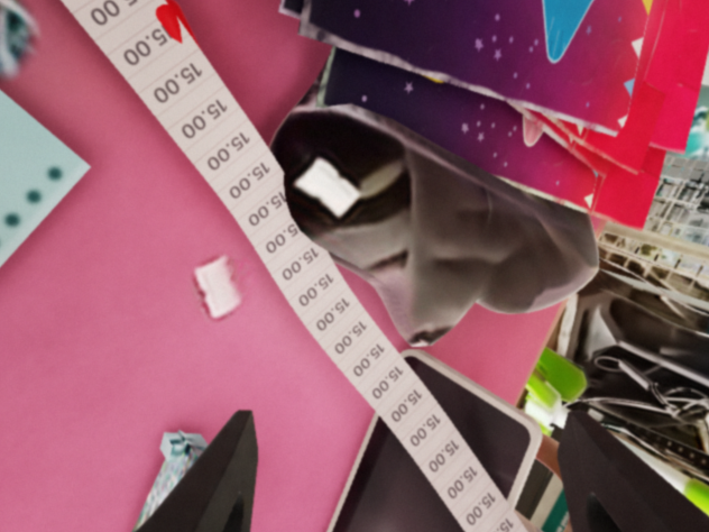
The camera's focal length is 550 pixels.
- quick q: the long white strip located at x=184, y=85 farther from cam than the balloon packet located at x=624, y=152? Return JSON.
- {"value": false}
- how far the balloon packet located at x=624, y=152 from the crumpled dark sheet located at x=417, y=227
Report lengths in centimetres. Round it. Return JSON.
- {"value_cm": 13}
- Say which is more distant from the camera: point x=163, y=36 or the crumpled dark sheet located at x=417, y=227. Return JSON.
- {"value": "crumpled dark sheet located at x=417, y=227"}
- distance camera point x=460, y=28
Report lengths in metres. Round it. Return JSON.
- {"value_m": 0.18}
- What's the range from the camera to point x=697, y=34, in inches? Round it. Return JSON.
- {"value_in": 11}
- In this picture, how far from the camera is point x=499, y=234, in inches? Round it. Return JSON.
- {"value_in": 10}
